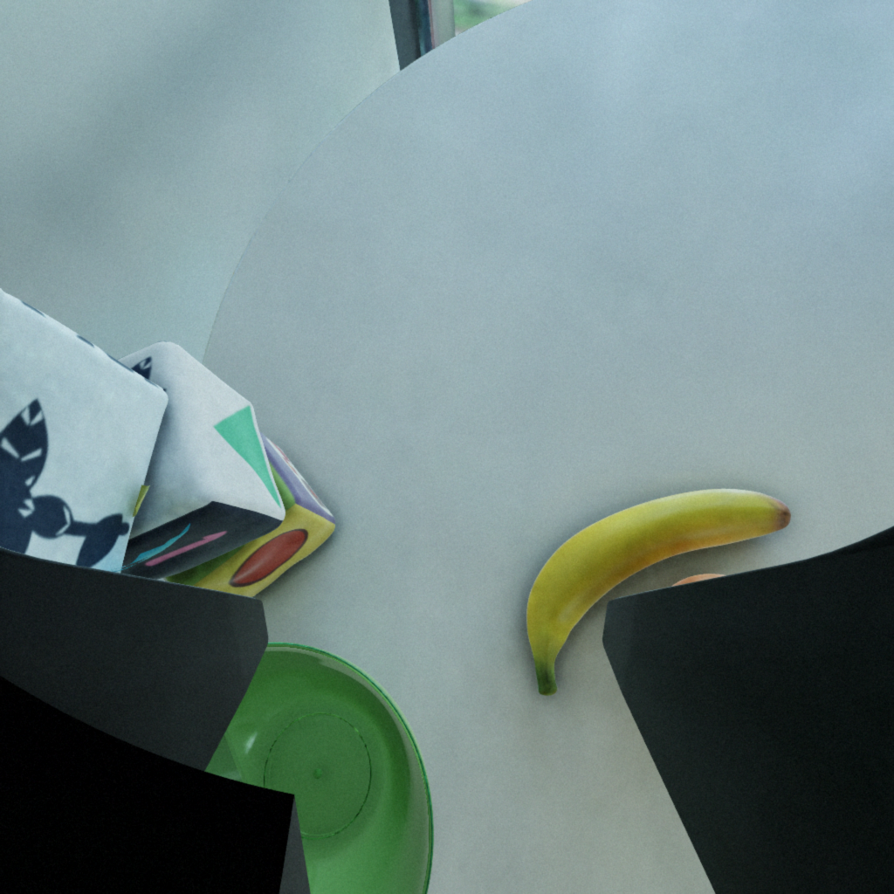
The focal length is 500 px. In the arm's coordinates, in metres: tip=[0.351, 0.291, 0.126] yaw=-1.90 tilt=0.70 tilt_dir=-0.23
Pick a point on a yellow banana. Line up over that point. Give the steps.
Yellow banana: at (620, 535)
Spot straight below the gripper: (470, 616)
Error right in the image ≈ 0.088 m
Error up in the image ≈ 0.044 m
Image right, in the arm's axes = (cos(yaw), sin(yaw)) = (cos(-1.90), sin(-1.90)) = (-0.323, -0.946)
Image up, in the arm's axes = (-sin(yaw), cos(yaw)) = (0.946, -0.323)
Move = error right × image right + error up × image up = 0.088 × (-0.323, -0.946) + 0.044 × (0.946, -0.323) = (0.013, -0.097) m
New position = tip + move = (0.351, 0.291) + (0.013, -0.097) = (0.364, 0.194) m
Distance to move = √(0.013² + (-0.097)²) = 0.098 m
Lined up to begin with (within 0.02 m)? 0.098 ≥ 0.02, so no
